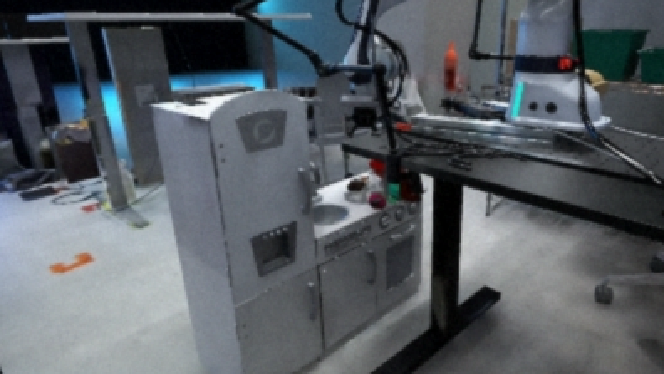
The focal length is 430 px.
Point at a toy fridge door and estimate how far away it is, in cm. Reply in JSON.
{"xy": [269, 353], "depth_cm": 117.6}
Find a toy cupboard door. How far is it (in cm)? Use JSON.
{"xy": [342, 299], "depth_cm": 136.3}
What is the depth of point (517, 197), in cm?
72.9
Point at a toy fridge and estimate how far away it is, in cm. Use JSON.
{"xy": [255, 126], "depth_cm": 99.7}
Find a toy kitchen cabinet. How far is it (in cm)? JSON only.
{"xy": [404, 244], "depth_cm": 156.6}
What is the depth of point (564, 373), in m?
1.31
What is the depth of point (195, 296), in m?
1.24
